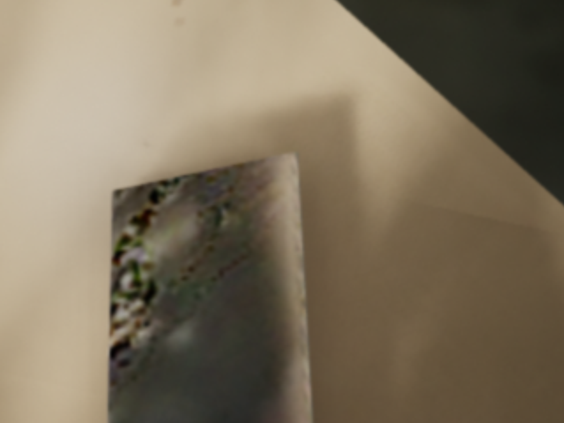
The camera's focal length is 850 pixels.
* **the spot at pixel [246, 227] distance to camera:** 10.6 cm.
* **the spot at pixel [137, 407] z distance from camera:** 9.8 cm.
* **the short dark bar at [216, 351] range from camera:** 10.0 cm.
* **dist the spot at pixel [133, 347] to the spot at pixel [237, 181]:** 2.5 cm.
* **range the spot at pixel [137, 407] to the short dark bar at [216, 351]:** 1.1 cm.
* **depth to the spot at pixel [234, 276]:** 10.4 cm.
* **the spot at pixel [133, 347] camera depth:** 10.0 cm.
